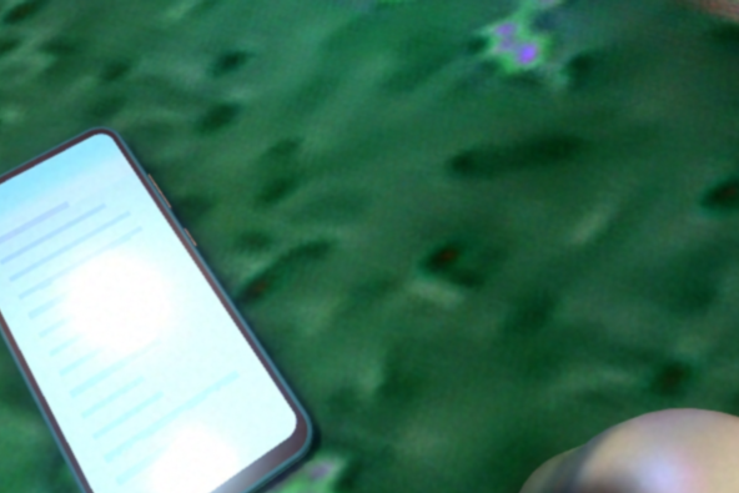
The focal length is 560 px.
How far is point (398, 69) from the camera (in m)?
0.26
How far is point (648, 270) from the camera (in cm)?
22.8
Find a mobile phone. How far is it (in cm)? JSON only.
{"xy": [120, 401], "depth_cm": 19.8}
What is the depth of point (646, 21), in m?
0.28
